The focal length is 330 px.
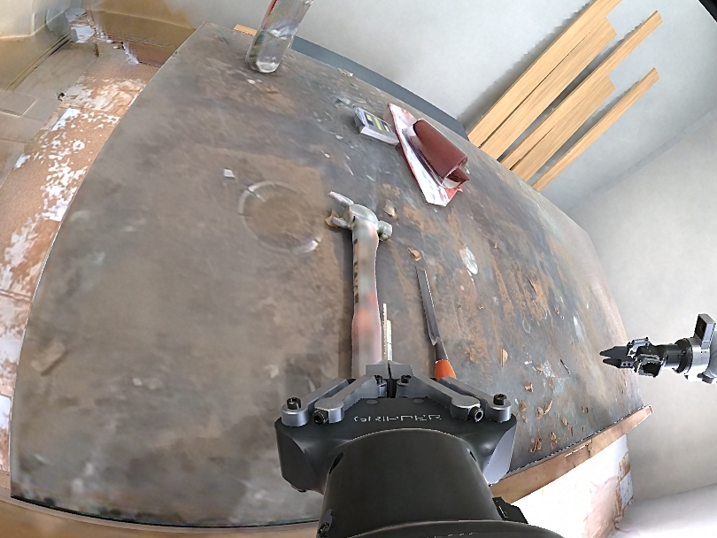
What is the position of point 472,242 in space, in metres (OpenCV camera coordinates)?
(0.192, -0.046, 0.537)

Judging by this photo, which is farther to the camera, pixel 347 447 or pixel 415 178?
pixel 415 178

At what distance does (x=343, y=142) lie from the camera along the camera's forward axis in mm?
478

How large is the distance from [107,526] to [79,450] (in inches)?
2.48

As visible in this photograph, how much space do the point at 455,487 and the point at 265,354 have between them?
0.774ft

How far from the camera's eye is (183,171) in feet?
1.013

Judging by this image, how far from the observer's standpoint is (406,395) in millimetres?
150

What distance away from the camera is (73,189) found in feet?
2.901

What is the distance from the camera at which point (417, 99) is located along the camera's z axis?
158.2 cm

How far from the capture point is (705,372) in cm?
37.4

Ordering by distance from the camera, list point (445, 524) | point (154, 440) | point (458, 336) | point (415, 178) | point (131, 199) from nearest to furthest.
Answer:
point (445, 524) < point (154, 440) < point (131, 199) < point (458, 336) < point (415, 178)

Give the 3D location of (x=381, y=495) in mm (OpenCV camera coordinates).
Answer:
(4, 47, 57)

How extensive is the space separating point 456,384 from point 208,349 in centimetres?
20.0

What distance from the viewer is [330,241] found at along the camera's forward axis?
0.370 metres

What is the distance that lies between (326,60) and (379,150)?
1080 millimetres

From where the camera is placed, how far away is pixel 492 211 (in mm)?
650

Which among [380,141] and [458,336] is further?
[380,141]
